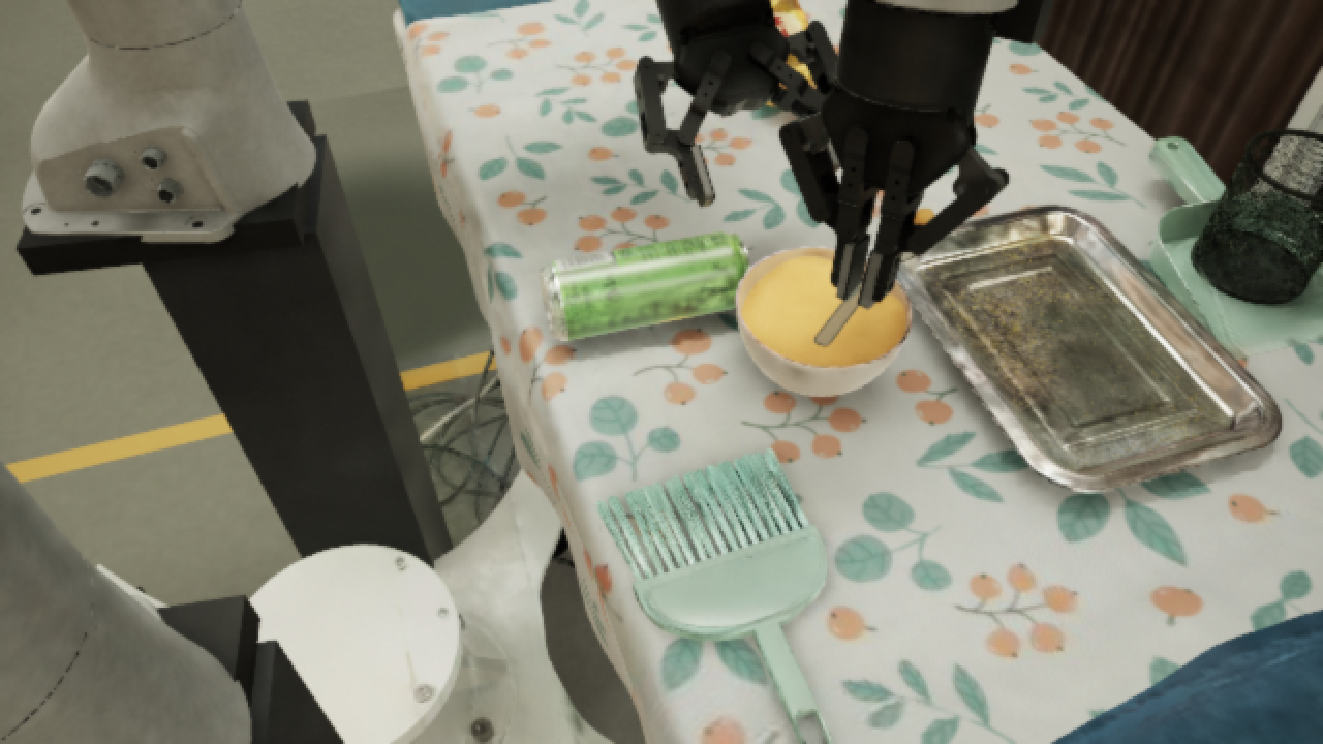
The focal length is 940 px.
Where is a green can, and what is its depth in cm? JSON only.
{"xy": [621, 273], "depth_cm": 65.1}
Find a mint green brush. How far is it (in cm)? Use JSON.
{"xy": [792, 579], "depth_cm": 54.4}
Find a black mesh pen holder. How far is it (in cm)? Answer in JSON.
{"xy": [1216, 253], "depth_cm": 74.3}
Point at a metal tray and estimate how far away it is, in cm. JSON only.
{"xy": [1071, 356], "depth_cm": 67.2}
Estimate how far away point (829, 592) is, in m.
0.549
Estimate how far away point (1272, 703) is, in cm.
50.7
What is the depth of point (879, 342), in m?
0.620
